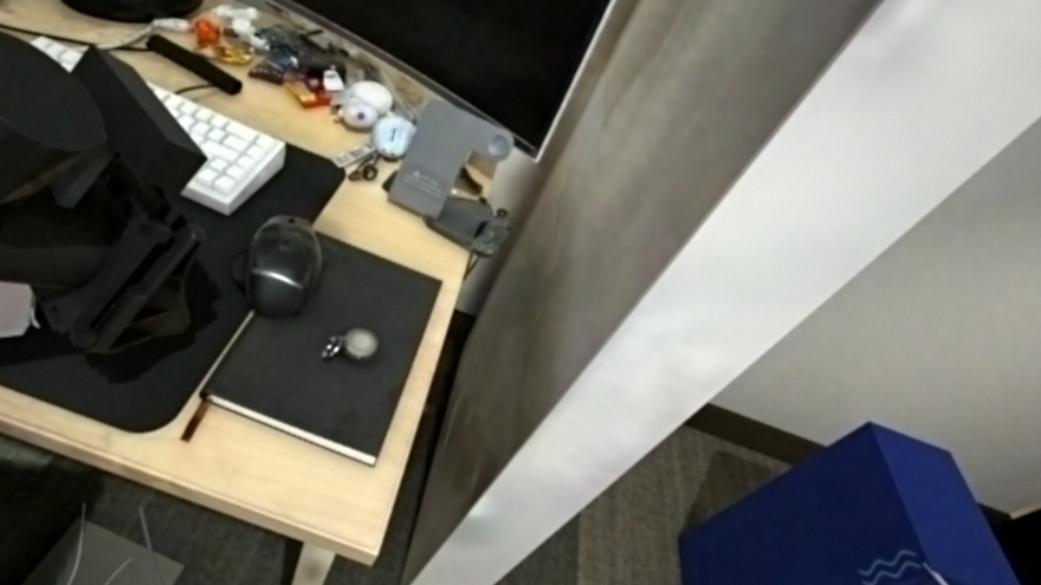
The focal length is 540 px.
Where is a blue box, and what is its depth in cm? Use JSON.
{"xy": [916, 532], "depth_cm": 77.3}
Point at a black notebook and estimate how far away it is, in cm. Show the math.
Pixel: (310, 396)
Edge pixels: (240, 332), (402, 395)
Size in pixels = √((402 − 240)² + (395 − 332)²) = 174 px
Real size ≈ 14.9 cm
Distance = focal length × real size ÷ size in pixels = 540 × 14.9 ÷ 174 = 46.2 cm
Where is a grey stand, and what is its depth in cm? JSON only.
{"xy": [439, 137], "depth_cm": 63.8}
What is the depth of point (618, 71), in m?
0.84
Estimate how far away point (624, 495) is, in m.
1.34
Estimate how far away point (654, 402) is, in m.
0.49
